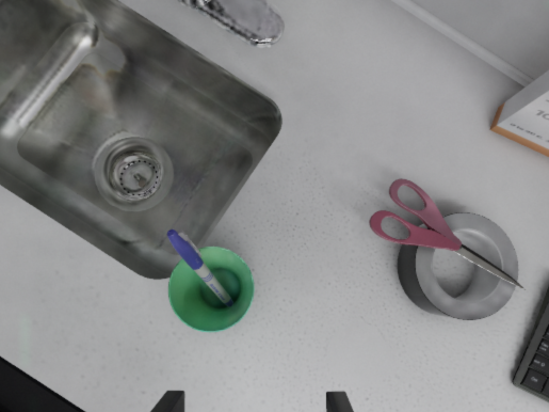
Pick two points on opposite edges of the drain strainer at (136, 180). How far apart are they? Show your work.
Physical span ≈ 7.5 cm
Endpoints: (136, 153), (136, 198)
Span in the image = 198 - 153 = 45 px
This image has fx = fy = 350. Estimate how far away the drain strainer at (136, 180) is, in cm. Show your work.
Distance from the camera = focal length * physical span / span in the image = 350 * 7.5 / 45 = 58.3 cm
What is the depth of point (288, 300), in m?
0.41
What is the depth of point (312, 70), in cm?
44.0
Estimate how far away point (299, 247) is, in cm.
41.6
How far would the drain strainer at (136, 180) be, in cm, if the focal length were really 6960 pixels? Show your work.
Distance from the camera = focal length * physical span / span in the image = 6960 * 7.5 / 45 = 1160.0 cm
